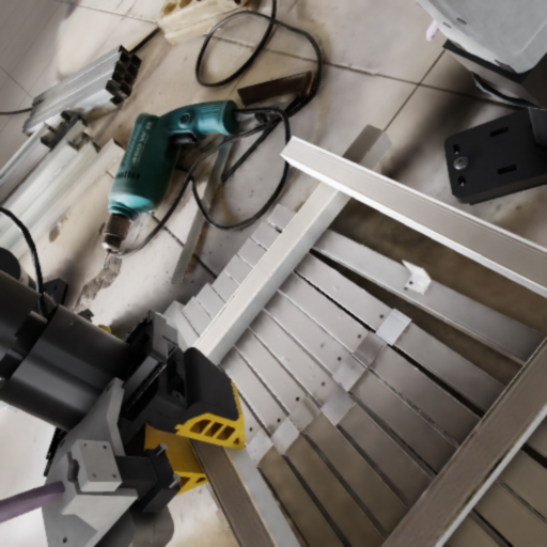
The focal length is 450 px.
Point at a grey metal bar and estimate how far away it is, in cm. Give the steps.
Location: (458, 371)
Endpoints: (440, 379), (458, 354)
Size in the image = √((458 - 440)² + (379 - 354)²) = 31 px
Real size ≈ 2.2 cm
Depth = focal length × real size / size in the image = 450 × 2.2 / 31 = 31.9 cm
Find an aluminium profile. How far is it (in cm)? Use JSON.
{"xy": [34, 228], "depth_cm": 86.2}
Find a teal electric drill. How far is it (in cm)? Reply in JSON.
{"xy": [127, 194], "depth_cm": 63.6}
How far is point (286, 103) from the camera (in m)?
0.601
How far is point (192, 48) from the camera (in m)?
0.821
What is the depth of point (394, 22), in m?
0.541
